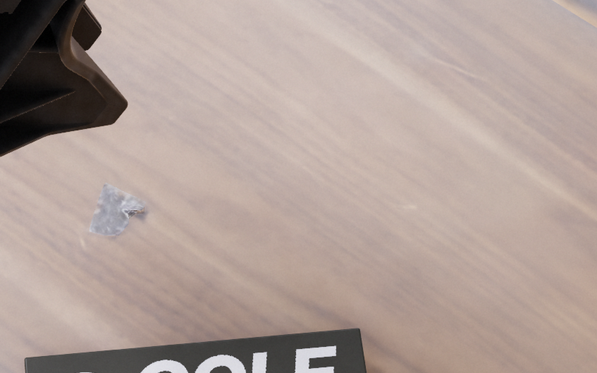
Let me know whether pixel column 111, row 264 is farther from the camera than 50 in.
no
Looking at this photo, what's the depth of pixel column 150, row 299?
The camera is 31.3 in from pixel column 150, row 299.
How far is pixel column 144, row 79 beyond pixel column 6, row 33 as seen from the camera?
It's 10.9 in deeper.
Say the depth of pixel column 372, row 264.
About 31.9 in from the camera.
